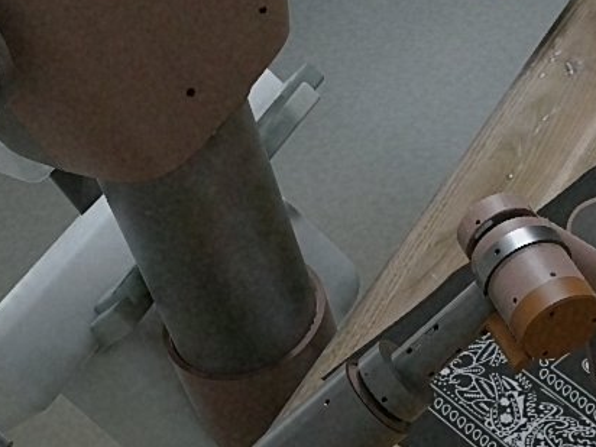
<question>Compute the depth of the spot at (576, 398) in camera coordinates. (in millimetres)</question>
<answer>1124 mm</answer>
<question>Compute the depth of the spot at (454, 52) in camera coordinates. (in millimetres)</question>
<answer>2889 mm</answer>
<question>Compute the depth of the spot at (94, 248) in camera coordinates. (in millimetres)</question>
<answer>1408 mm</answer>
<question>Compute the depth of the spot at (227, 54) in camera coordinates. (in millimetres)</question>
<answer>1064 mm</answer>
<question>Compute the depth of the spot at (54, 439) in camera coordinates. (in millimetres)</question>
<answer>2388 mm</answer>
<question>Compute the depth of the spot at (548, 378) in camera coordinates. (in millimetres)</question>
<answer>1145 mm</answer>
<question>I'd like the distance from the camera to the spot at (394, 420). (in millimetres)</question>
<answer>814 mm</answer>
